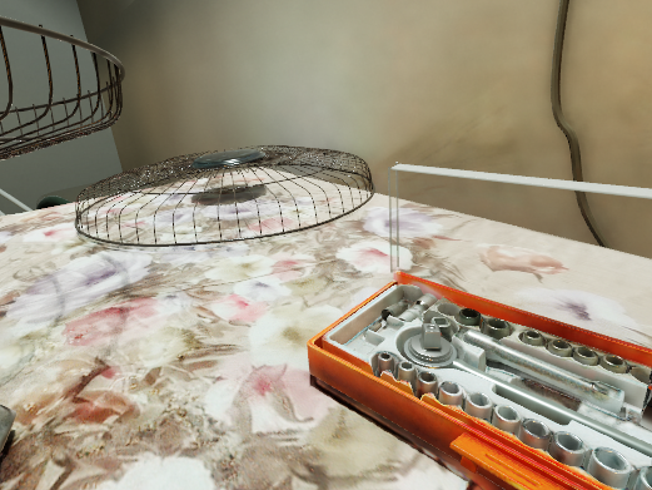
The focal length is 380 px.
1. Tell me the distance between the camera and pixel 467,463. Answer in inches. Digits only.
6.9
2. Give me the depth of pixel 577,463. Answer in inches. Digits only.
6.5
3. Give the depth of pixel 532,325 relative to the camera. Answer in inches. Digits only.
9.9
